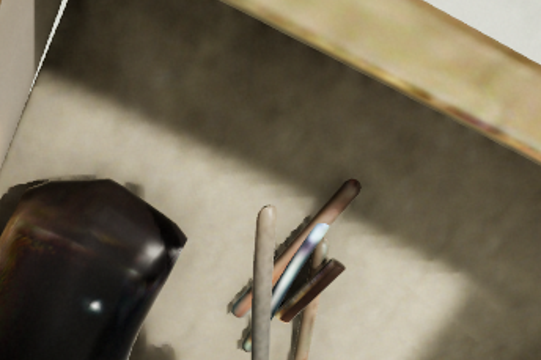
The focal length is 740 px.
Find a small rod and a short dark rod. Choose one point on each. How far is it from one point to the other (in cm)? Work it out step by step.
Small rod: pixel (343, 195), depth ≈ 19.6 cm
Short dark rod: pixel (298, 304), depth ≈ 20.6 cm
Gap across the image ≈ 3.1 cm
Depth gap = 20.6 - 19.6 = 1.0 cm
Straight-line distance = sqrt(gap across the image^2 + depth gap^2) = sqrt(3.1^2 + 1.0^2) = 3.3 cm
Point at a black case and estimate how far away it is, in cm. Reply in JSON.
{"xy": [73, 274], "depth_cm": 18.4}
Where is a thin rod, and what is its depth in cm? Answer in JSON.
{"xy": [264, 290], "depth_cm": 15.7}
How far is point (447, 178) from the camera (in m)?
0.199
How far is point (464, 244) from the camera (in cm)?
20.9
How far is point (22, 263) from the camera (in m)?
0.186
